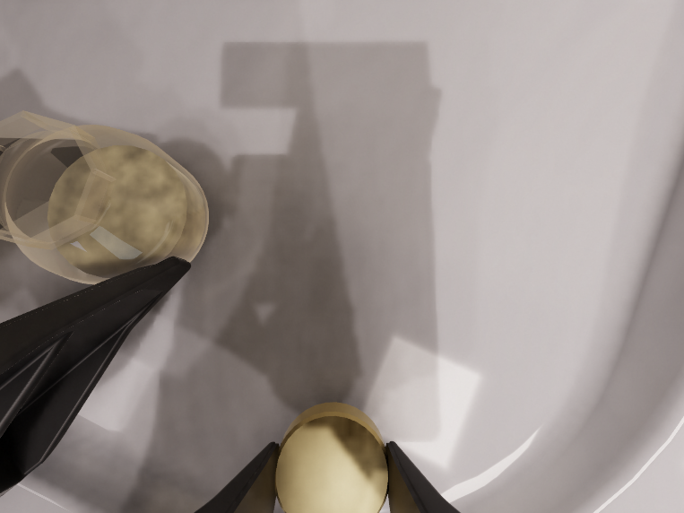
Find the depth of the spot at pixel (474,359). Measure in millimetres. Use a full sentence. The estimated depth of the spot at pixel (474,359) from the camera is 131 millimetres.
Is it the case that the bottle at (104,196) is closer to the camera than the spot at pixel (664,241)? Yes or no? yes
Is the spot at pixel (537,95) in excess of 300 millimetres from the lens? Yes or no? no
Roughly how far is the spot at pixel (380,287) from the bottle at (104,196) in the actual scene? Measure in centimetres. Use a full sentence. The distance separating the spot at pixel (380,287) and the bottle at (104,196) is roughly 9.9 centimetres.
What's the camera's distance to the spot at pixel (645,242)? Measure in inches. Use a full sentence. The camera sees the spot at pixel (645,242) at a depth of 5.3 inches.
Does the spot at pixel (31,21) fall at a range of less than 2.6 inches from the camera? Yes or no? no
